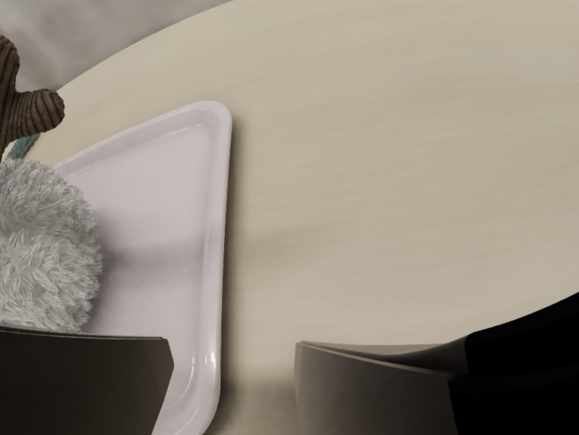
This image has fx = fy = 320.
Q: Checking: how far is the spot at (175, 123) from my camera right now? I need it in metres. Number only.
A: 0.194
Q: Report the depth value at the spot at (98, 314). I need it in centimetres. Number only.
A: 14.5
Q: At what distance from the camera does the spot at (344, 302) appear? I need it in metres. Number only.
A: 0.119
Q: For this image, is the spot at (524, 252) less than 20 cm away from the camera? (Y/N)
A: Y
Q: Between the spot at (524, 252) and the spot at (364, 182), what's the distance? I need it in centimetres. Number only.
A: 7.9
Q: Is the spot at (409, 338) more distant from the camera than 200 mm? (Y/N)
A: N
